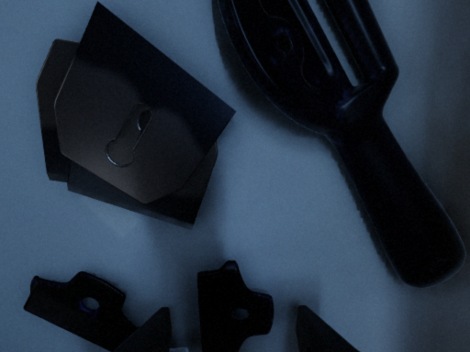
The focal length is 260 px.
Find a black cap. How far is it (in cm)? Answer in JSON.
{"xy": [218, 293], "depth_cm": 10.4}
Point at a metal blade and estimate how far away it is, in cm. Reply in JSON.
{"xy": [103, 93], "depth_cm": 7.6}
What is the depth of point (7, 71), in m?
0.078
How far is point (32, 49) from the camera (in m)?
0.076
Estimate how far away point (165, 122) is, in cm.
7.9
